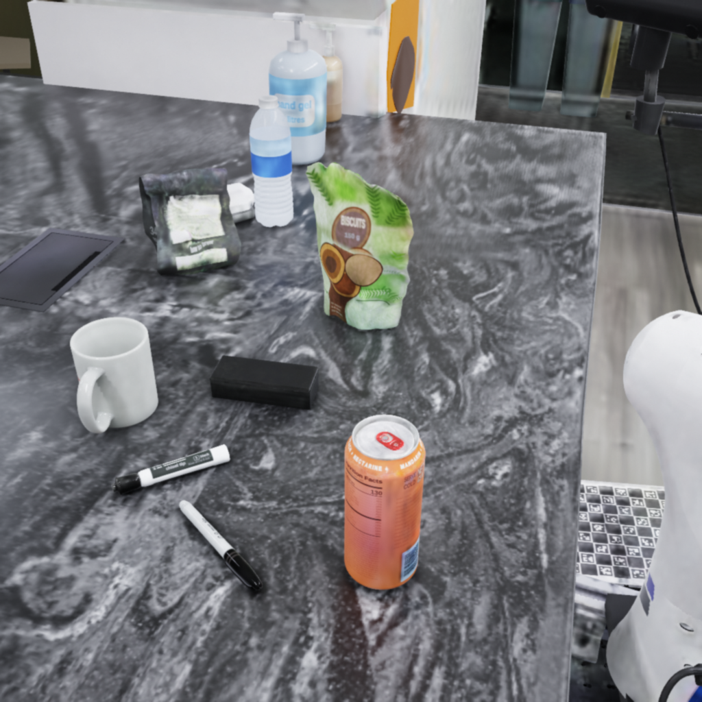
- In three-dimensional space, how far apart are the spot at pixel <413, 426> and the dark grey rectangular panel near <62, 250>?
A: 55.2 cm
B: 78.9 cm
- B
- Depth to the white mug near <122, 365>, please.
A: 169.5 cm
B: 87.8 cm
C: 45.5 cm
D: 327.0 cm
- B
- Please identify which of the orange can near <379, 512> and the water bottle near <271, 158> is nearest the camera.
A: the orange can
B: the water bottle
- A
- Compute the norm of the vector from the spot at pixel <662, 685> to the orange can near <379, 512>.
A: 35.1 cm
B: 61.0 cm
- A
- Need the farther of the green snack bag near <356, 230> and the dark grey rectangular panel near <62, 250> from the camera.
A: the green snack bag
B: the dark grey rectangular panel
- B
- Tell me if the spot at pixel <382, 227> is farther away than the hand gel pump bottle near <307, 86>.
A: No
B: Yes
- A
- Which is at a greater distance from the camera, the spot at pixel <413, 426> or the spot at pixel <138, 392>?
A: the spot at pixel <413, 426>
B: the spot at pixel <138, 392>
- B
